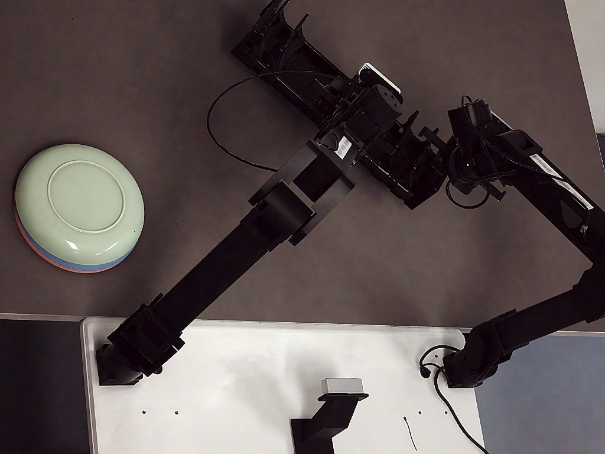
> What depth would a depth sensor at the camera report for the pink plate at (27,240)?
Approximately 6.8 ft
> Compared to 0.26 ft, is the green plate at (84,217) wider? Yes or no?
Yes
> From where this photo was taken, how far away is the green plate at (84,217)?
Approximately 6.9 ft
